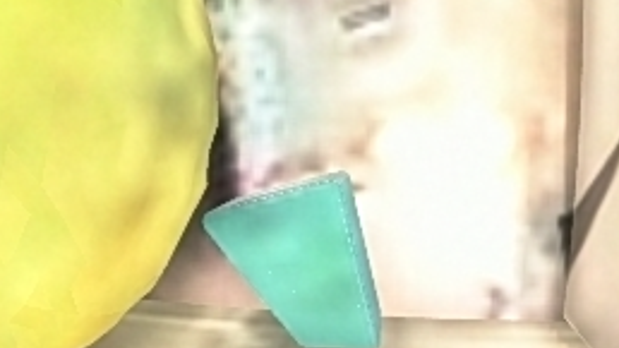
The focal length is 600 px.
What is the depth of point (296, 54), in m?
0.07
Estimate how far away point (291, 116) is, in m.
0.07
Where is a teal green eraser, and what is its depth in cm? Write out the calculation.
Location: (279, 236)
Opposite edges: (273, 188), (313, 347)
Apparent span = √((313 − 273)² + (347 − 188)²) = 164 px
Physical span ≈ 1.6 cm
Distance from the camera = focal length × physical span / apparent span = 600 × 1.6 / 164 = 5.9 cm
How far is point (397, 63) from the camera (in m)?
0.07
